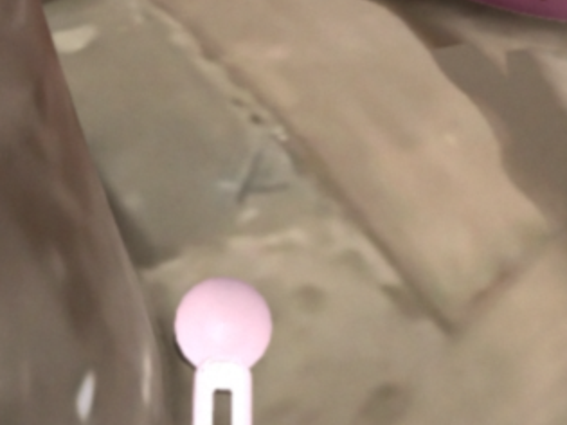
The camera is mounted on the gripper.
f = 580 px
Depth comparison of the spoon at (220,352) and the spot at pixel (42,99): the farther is the spoon at (220,352).
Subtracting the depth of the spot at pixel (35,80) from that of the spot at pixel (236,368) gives 7.2 cm.
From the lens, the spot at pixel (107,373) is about 9.8 cm away.
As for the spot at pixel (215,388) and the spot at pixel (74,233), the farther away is the spot at pixel (215,388).
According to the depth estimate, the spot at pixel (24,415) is 7.4 cm from the camera.
